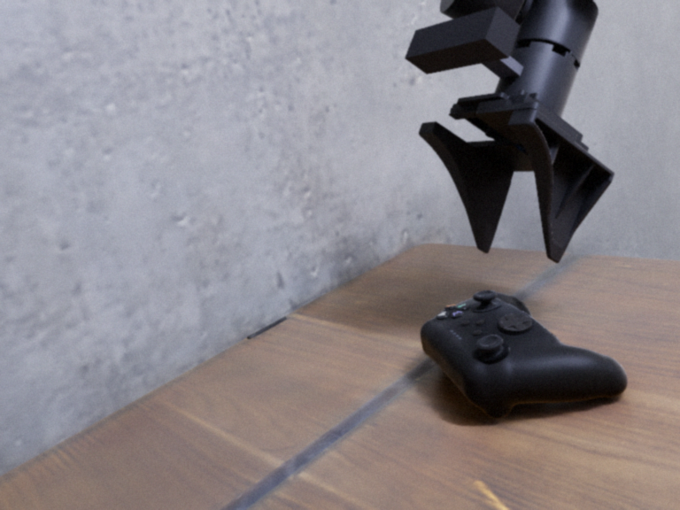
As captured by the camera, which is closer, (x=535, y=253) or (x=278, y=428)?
(x=278, y=428)

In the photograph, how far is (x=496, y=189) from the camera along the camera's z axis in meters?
0.587

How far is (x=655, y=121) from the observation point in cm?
119.3

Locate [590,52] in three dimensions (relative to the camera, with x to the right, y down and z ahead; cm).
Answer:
(39.5, -31.9, 105.3)

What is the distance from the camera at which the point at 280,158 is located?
71.1cm

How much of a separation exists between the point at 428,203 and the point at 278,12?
30.1 cm

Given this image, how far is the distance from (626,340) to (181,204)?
16.17 inches

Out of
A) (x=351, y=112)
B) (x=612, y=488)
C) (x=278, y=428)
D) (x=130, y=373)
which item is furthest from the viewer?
(x=351, y=112)

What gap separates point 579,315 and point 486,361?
16.1 cm

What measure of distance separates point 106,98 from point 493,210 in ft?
1.172

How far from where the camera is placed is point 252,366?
0.624 meters

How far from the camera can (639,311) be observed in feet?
1.761

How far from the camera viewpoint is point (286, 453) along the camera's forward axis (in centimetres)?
47.1

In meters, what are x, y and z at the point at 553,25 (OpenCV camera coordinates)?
(0.167, -0.179, 0.521)

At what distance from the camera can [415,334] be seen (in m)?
0.600

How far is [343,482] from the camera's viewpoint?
16.70 inches

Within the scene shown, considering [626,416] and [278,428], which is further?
[278,428]
